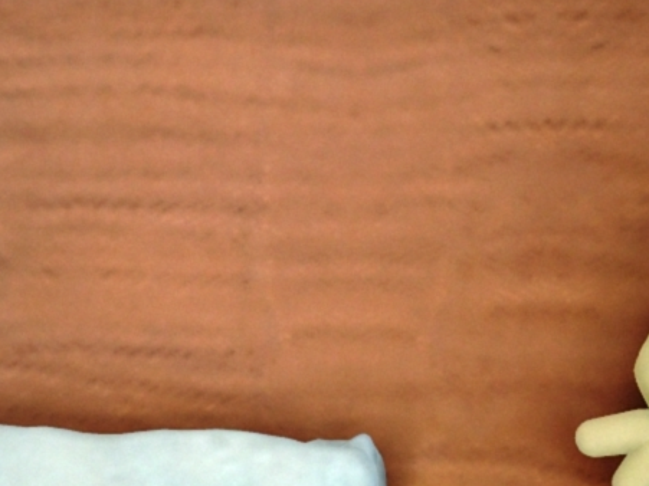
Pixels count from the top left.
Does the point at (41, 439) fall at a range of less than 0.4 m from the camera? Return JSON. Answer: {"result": true}
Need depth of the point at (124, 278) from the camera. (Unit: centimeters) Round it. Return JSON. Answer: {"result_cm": 17}
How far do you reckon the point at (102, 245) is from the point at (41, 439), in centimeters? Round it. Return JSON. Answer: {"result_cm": 3}
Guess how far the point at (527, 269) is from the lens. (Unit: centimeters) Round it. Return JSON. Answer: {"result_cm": 16}
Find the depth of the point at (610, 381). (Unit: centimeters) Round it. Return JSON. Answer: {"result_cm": 16}
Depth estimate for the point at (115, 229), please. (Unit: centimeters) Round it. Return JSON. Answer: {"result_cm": 17}
